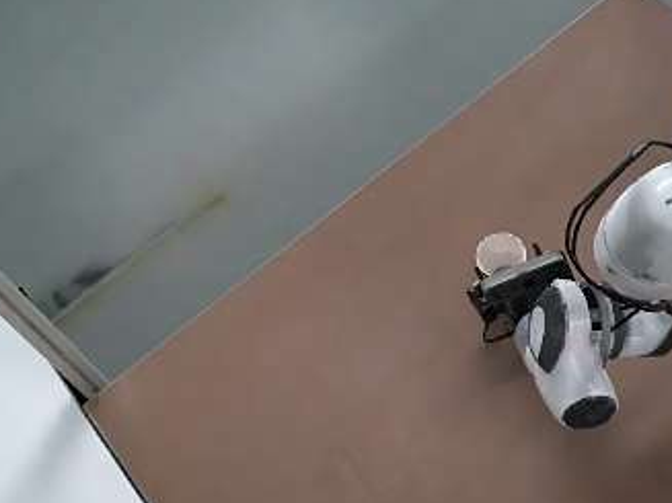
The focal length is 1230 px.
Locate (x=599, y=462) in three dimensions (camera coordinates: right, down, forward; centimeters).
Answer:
(36.4, 29.3, 173.3)

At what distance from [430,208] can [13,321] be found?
2.254 feet

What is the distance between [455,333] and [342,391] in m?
0.19

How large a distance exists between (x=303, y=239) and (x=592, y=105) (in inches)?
20.39

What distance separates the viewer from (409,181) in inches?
79.57

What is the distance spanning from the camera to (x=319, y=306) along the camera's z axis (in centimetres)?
194.8

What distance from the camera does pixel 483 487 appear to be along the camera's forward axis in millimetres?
1752

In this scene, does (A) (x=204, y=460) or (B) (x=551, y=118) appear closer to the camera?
(A) (x=204, y=460)

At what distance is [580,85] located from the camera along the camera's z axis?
203.5 centimetres

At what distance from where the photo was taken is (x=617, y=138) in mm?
1972

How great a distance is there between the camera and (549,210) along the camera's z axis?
76.29 inches

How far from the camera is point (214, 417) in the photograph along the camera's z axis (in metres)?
1.90

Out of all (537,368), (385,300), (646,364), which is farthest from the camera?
(385,300)

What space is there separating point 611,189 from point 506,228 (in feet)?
0.56

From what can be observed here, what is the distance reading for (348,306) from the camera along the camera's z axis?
1.94 meters

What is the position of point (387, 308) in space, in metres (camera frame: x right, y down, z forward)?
(0.080, 0.089, 1.919)

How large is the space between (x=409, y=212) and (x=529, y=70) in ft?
1.07

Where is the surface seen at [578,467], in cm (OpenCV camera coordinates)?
(33.6, 30.0, 173.6)

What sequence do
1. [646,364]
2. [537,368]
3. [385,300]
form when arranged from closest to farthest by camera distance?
[537,368] → [646,364] → [385,300]

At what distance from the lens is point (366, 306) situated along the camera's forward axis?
1.93 metres

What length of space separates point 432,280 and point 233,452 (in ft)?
1.34

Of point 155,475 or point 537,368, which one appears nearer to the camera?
point 537,368
